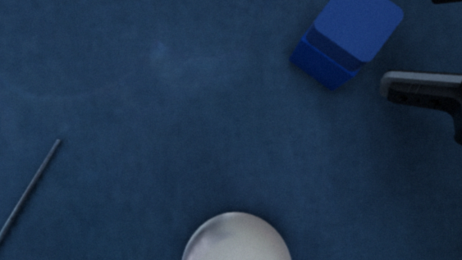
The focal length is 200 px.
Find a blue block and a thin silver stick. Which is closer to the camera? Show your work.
Blue block: at (353, 11), depth ≈ 17.1 cm
Thin silver stick: at (44, 163), depth ≈ 22.0 cm
Depths: 17.1 < 22.0
Closer: blue block
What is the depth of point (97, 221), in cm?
21.9
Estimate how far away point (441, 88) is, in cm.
11.7
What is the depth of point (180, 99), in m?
0.23
